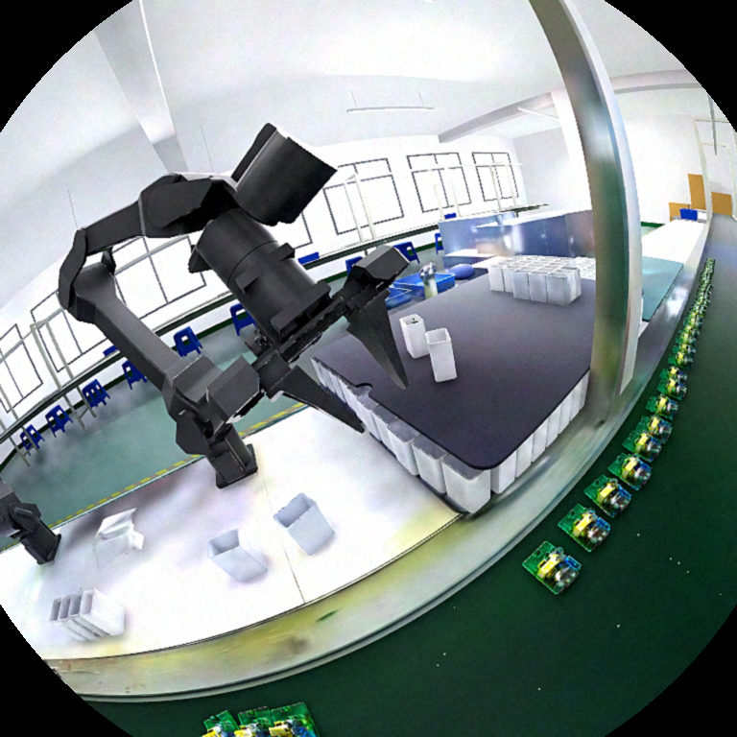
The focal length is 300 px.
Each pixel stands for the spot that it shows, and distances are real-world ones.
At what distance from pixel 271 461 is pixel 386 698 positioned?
31.5 cm

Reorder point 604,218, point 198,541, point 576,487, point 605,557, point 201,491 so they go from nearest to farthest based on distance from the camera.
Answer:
point 605,557
point 604,218
point 576,487
point 198,541
point 201,491

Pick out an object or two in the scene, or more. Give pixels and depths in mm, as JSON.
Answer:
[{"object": "white cloth", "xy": [122, 534], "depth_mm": 282}, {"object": "metal rail", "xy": [511, 517], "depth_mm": 216}, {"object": "empty case", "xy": [558, 291], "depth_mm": 408}, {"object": "circuit board", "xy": [606, 491], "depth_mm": 194}]

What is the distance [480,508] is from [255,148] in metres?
0.342

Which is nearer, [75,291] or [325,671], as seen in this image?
[325,671]

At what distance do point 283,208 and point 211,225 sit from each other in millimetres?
63

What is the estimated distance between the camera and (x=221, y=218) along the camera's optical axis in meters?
0.195

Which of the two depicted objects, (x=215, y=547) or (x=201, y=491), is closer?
(x=215, y=547)

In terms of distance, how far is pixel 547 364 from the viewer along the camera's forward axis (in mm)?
294

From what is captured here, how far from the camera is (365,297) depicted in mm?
232

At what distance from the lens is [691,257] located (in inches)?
23.43

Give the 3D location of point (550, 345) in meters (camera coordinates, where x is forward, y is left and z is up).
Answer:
(0.323, -0.223, 0.028)

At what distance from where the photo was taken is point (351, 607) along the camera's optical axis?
0.602 ft

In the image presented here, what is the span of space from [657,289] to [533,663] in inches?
30.96

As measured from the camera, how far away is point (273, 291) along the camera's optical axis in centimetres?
20.0

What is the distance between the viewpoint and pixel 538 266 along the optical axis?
0.486m

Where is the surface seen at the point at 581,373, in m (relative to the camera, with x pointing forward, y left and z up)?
(0.260, -0.221, -0.005)

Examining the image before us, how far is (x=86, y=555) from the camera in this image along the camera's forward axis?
9.88 inches
